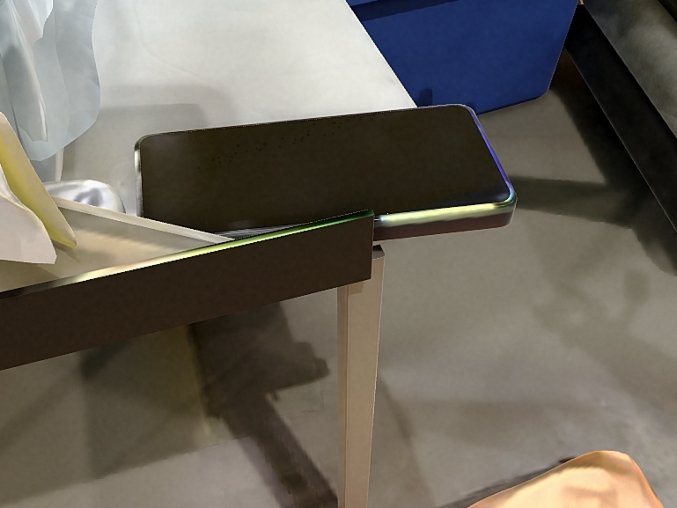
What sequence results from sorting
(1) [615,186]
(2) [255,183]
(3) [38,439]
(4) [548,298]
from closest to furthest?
(2) [255,183], (3) [38,439], (4) [548,298], (1) [615,186]

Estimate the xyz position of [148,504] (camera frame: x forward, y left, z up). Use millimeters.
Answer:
(633, 173, -227)

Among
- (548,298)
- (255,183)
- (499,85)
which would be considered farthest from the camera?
(499,85)

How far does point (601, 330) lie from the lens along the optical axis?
0.766 metres

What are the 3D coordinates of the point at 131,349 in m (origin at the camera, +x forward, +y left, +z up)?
(0.749, 0.222, -0.103)

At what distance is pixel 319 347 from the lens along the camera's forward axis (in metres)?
0.751

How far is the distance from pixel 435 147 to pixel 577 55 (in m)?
0.797

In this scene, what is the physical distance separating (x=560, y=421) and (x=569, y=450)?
31 mm

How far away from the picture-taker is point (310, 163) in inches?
12.38

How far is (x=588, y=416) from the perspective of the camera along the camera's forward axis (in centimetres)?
69.3

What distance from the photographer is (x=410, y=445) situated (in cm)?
67.1

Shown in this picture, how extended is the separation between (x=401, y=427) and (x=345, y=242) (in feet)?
1.459

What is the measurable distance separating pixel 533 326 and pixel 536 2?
1.428 ft

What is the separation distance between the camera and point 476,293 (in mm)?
803

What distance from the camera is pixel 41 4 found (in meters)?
0.364

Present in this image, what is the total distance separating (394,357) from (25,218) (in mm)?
560

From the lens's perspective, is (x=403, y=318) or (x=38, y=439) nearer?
(x=38, y=439)

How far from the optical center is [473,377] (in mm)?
725

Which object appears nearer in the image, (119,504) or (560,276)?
(119,504)

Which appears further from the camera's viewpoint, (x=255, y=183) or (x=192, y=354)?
(x=192, y=354)

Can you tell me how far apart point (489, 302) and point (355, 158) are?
51.4 cm

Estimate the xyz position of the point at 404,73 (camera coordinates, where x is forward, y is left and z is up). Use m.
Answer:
(0.908, -0.086, 0.234)

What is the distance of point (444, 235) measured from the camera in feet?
2.845
